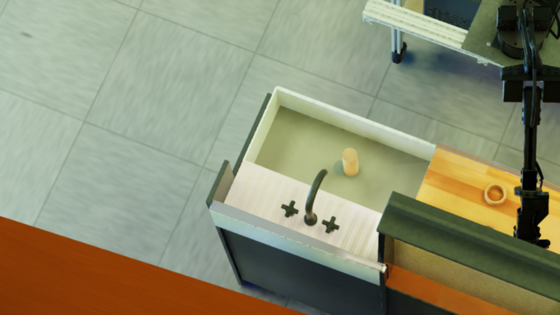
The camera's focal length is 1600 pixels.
Input: Farther one, the surface at (465,95) or the wooden ring at (493,185)?
Output: The farther one is the surface at (465,95).
Input: Who's farther from the camera here, the surface at (41,123) or the tall wooden cylinder at (350,167)?
Output: The surface at (41,123), I'd say.
Input: So how far away from us is the surface at (361,62) in this picture?
Output: About 3.73 meters from the camera.
Input: From where this photo was taken, how far away is the surface at (191,191)?
Output: The camera is 3.65 meters from the surface at (191,191).
Input: Distance of the surface at (170,115) from the lens?
Output: Roughly 3.72 meters from the viewpoint.
Input: What depth does the camera see the surface at (453,64) at?
Output: Estimated at 3.71 meters.
Input: I want to know how far the surface at (556,174) is from the camera.
Output: Close to 3.61 meters.
